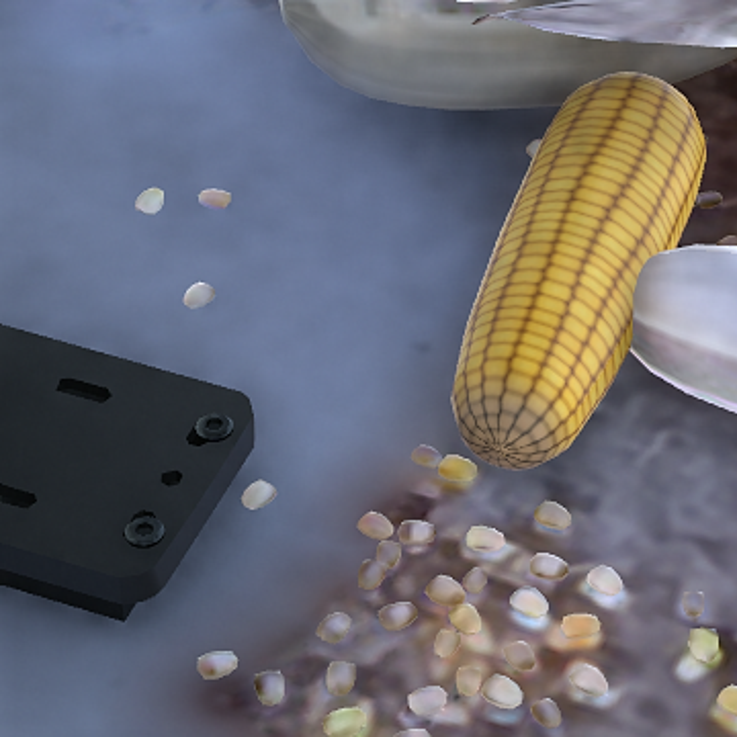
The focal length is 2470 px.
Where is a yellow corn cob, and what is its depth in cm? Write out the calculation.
Position in the image: (596, 162)
Edges: (498, 237), (632, 297)
Span in the image = sqrt((632 - 498)**2 + (297 - 237)**2) = 147 px
Real span ~ 4.2 cm
Distance = focal length * real span / span in the image = 2470 * 4.2 / 147 = 70.6 cm
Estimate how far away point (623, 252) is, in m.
0.666
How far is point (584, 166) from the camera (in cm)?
68.1
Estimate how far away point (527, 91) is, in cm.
74.4
